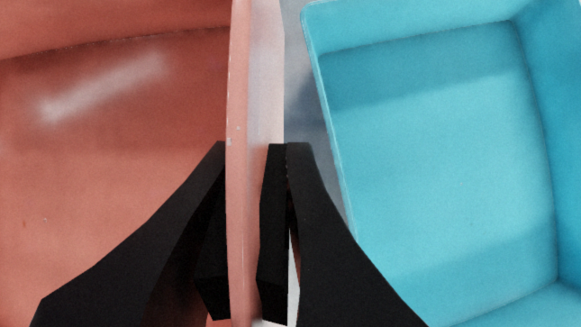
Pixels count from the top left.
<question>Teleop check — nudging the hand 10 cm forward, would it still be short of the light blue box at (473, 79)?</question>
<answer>yep</answer>
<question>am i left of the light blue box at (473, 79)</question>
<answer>yep</answer>
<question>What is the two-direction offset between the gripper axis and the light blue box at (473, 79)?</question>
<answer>right by 17.6 cm / down by 5.7 cm</answer>
